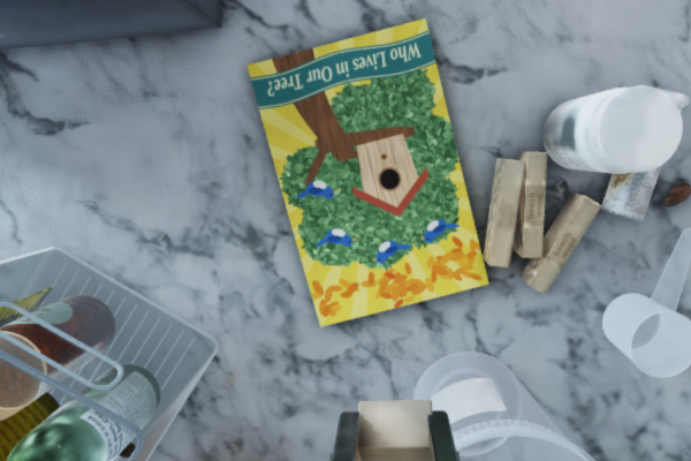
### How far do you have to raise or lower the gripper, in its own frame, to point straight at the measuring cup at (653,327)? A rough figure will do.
down by 0.04 metres

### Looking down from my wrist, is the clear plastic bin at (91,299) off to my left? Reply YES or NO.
YES

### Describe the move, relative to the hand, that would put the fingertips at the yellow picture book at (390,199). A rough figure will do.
left by 0.00 metres, up by 0.06 metres, forward by 0.20 metres

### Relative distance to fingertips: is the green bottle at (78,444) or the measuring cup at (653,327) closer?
the green bottle

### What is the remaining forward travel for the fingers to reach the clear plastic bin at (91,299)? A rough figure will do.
approx. 0.17 metres

